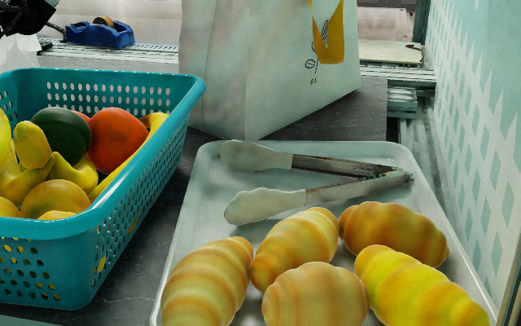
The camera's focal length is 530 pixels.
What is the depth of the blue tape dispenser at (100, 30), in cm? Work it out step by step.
True size ≈ 15.5 cm
Edge pixels: (66, 26), (134, 35)
Apparent size = √((134 - 66)² + (35 - 26)²) = 69 px
Distance = focal length × true size / apparent size = 530 × 15.5 / 69 = 119.1 cm
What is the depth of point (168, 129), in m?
0.50
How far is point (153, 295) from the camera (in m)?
0.45
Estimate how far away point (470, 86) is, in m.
0.63
